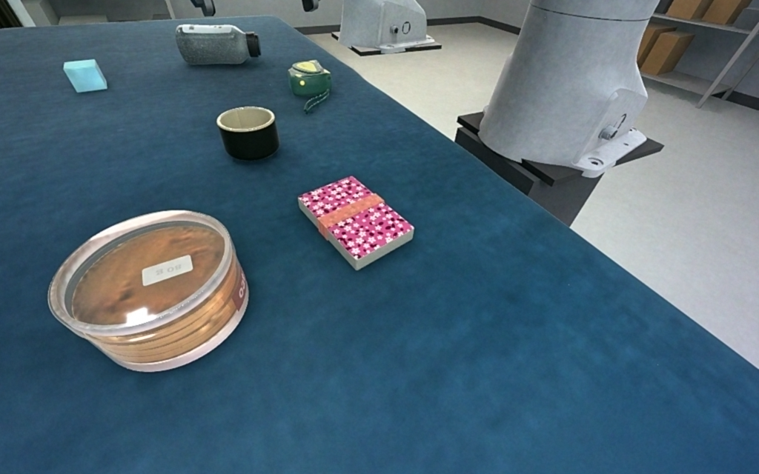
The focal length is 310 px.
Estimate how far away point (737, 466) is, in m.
0.161
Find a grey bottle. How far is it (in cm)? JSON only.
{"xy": [216, 45], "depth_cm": 53.2}
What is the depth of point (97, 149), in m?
0.347
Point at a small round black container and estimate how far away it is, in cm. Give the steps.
Position in the image: (236, 130)
Opposite edges: (222, 140), (276, 127)
Apparent size = sqrt((276 - 222)^2 + (140 - 127)^2) = 56 px
True size ≈ 5.6 cm
Distance from the camera = focal length * true size / apparent size = 310 * 5.6 / 56 = 31.0 cm
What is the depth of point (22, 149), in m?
0.340
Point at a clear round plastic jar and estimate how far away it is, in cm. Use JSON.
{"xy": [162, 309], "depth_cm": 15.5}
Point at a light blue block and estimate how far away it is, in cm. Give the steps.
Position in the image: (90, 71)
Opposite edges: (83, 60), (87, 91)
Apparent size = sqrt((87 - 83)^2 + (91 - 60)^2) = 31 px
True size ≈ 4.4 cm
Distance from the camera = focal length * true size / apparent size = 310 * 4.4 / 31 = 44.0 cm
